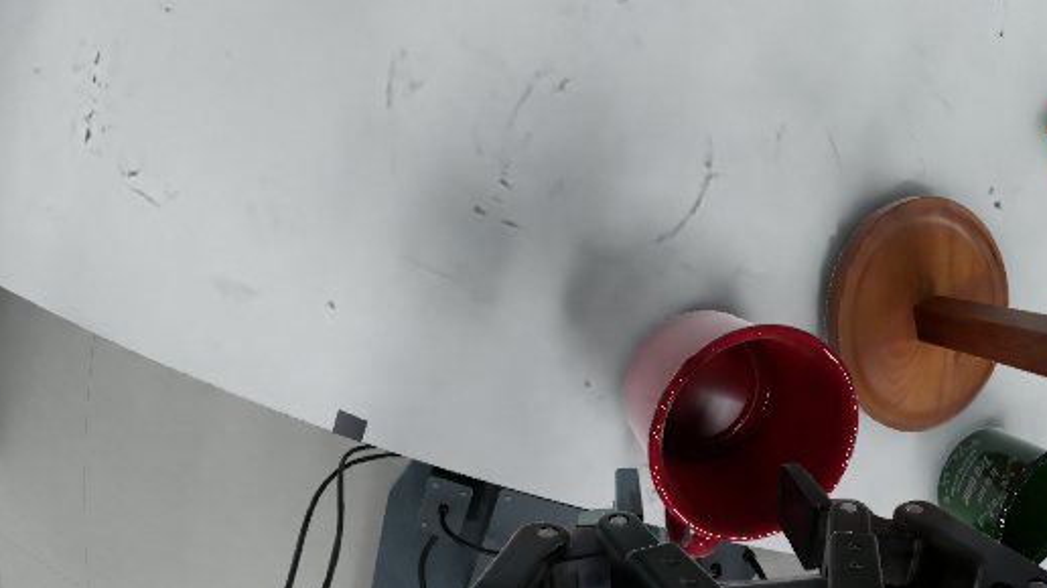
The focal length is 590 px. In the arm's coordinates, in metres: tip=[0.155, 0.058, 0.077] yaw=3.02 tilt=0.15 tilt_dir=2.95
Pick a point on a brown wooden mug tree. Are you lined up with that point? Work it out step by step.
Brown wooden mug tree: pixel (887, 321)
Spot straight below the gripper: (635, 395)
Error right in the picture ≈ 0.152 m
Error up in the picture ≈ 0.038 m
Picture right, in the arm's axes = (cos(yaw), sin(yaw)) = (cos(3.02), sin(3.02)) = (-0.993, 0.121)
Picture up, in the arm's axes = (-sin(yaw), cos(yaw)) = (-0.121, -0.993)
Move = error right * picture right + error up * picture up = 0.152 * (-0.993, 0.121) + 0.038 * (-0.121, -0.993) = (-0.156, -0.019) m
Target = tip + move = (0.155, 0.058) + (-0.156, -0.019) = (-0.001, 0.039) m
Distance to move = sqrt((-0.156)^2 + (-0.019)^2) = 0.157 m
Lined up (within 0.02 m)? 0.157 >= 0.02, so no
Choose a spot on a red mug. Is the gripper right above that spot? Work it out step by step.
Red mug: pixel (713, 390)
Spot straight below the gripper: (635, 395)
Error right in the picture ≈ 0.044 m
Error up in the picture ≈ 0.000 m
Picture right, in the arm's axes = (cos(yaw), sin(yaw)) = (cos(3.02), sin(3.02)) = (-0.993, 0.121)
Picture up, in the arm's axes = (-sin(yaw), cos(yaw)) = (-0.121, -0.993)
Move = error right * picture right + error up * picture up = 0.044 * (-0.993, 0.121) + 0.000 * (-0.121, -0.993) = (-0.044, 0.005) m
Target = tip + move = (0.155, 0.058) + (-0.044, 0.005) = (0.111, 0.063) m
Distance to move = sqrt((-0.044)^2 + 0.005^2) = 0.044 m
Lined up (within 0.02 m)? 0.044 >= 0.02, so no
